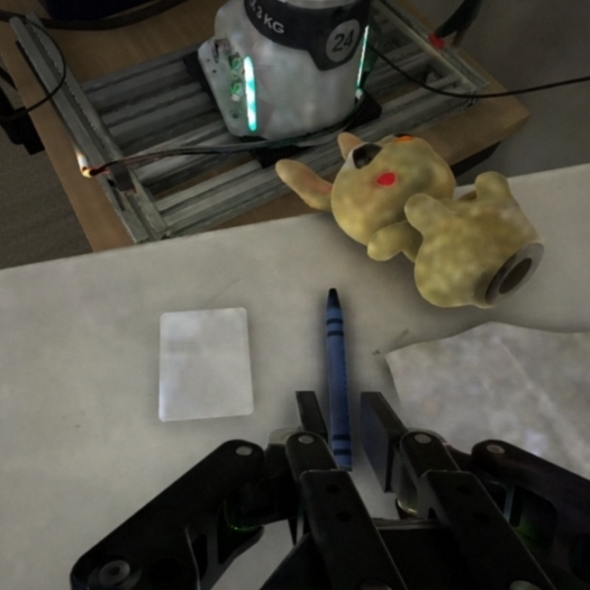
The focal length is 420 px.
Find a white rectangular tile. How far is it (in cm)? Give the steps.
Location: (206, 346)
Edges: (199, 310), (207, 417)
Span in pixels = sqrt((207 - 199)**2 + (417 - 310)**2) = 107 px
Physical span ~ 5.0 cm
Depth = focal length * physical span / span in pixels = 420 * 5.0 / 107 = 19.6 cm
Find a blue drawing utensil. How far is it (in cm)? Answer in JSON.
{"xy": [343, 458], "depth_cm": 16.9}
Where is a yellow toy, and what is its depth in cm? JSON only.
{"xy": [391, 172], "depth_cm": 18.3}
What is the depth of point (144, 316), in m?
0.202
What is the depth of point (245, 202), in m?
0.500
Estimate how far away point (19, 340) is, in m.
0.197
